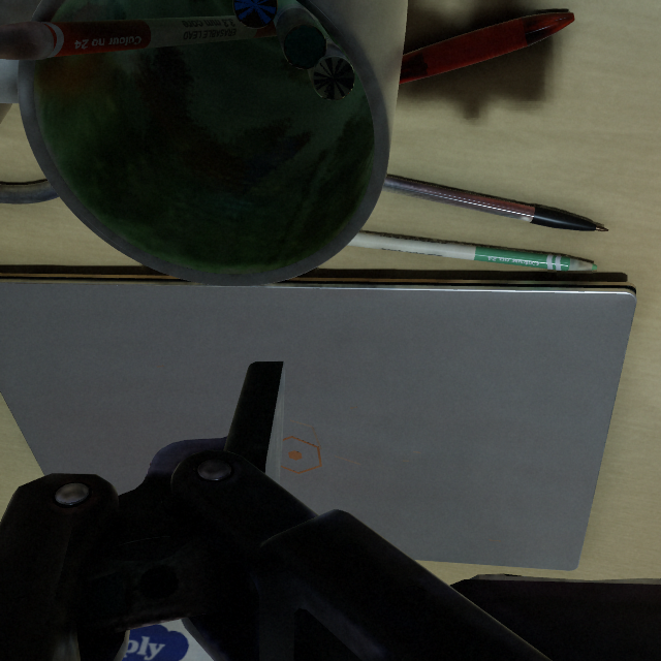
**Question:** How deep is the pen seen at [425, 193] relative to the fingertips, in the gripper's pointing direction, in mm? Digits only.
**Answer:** 188

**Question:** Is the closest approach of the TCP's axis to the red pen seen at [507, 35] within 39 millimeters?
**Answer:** no

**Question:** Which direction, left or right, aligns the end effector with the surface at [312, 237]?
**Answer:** left

